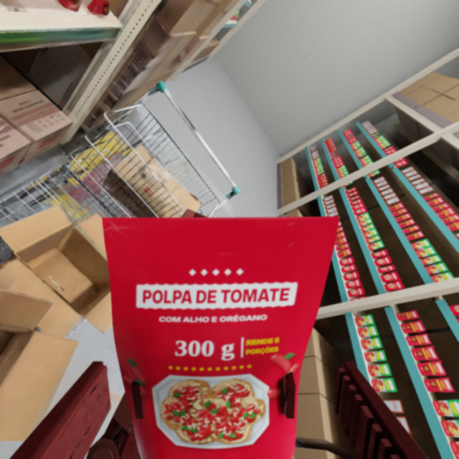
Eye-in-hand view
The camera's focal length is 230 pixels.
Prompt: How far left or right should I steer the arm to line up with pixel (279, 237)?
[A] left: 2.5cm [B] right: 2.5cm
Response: [B] right: 2.5cm

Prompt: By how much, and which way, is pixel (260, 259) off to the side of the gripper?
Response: Right: 1.7cm

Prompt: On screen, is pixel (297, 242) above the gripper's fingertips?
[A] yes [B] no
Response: [A] yes

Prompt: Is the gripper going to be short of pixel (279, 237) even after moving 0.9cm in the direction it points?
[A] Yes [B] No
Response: [A] Yes

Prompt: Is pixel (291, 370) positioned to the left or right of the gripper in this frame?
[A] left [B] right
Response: [B] right

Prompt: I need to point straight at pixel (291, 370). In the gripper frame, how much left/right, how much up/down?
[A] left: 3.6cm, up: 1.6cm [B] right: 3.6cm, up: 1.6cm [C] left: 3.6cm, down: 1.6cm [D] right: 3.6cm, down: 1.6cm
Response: [D] right: 3.6cm, down: 1.6cm

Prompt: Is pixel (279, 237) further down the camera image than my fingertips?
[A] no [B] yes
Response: [A] no

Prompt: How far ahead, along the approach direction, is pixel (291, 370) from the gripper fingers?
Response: 2.5cm

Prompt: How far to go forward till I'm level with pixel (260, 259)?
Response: 2.0cm

